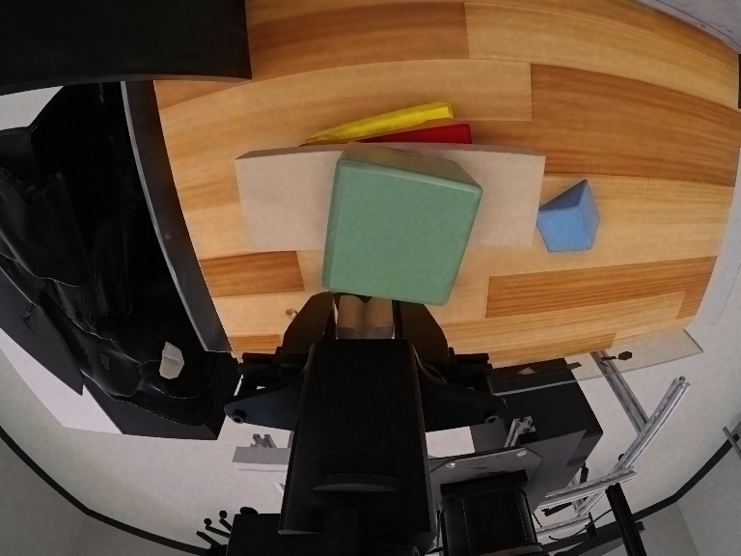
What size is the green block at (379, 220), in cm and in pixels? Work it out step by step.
Physical span ≈ 2.8 cm
Edge pixels: (329, 213), (469, 235)
Span in pixels = √((469 − 329)² + (235 − 213)²) = 142 px
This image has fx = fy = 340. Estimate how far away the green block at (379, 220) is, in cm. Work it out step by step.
Depth = focal length × physical span ÷ span in pixels = 340 × 2.8 ÷ 142 = 6.7 cm
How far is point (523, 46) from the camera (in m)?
0.127
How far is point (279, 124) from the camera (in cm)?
15.0
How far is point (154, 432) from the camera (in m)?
0.390
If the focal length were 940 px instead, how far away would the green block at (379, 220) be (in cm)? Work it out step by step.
Depth = focal length × physical span ÷ span in pixels = 940 × 2.8 ÷ 142 = 18.5 cm
